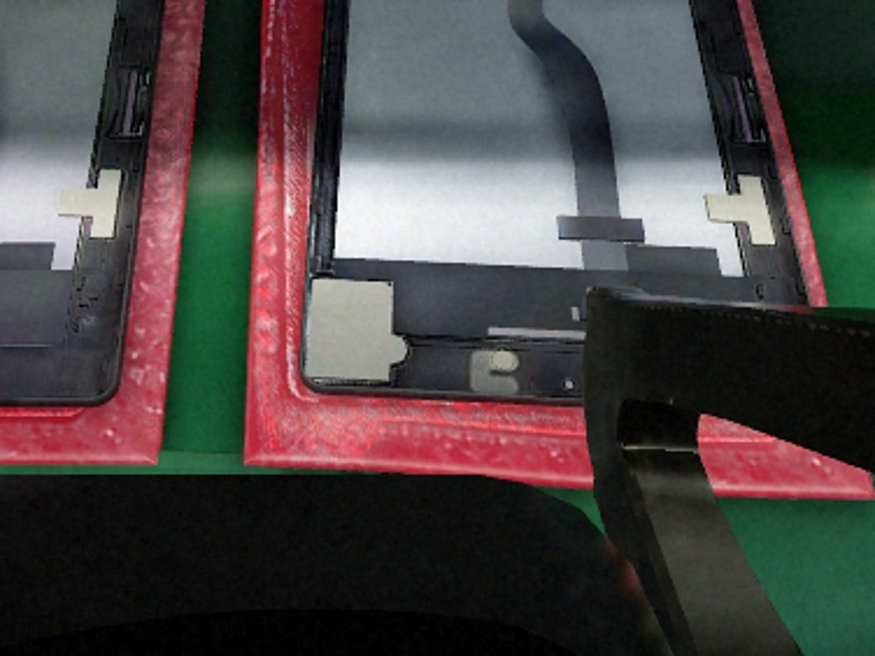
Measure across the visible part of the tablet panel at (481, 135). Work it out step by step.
True size ~ 16.5 cm
Edge pixels: (314, 130), (772, 144)
Size in pixels = sqrt((772 - 314)**2 + (144 - 130)**2) = 458 px
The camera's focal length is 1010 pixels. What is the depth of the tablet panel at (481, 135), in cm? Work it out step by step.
Depth = focal length * true size / size in pixels = 1010 * 16.5 / 458 = 36.4 cm
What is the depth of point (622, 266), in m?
0.333
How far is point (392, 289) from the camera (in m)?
0.330
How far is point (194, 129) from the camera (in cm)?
38.3
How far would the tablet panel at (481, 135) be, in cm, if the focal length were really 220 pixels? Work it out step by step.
Depth = focal length * true size / size in pixels = 220 * 16.5 / 458 = 7.9 cm
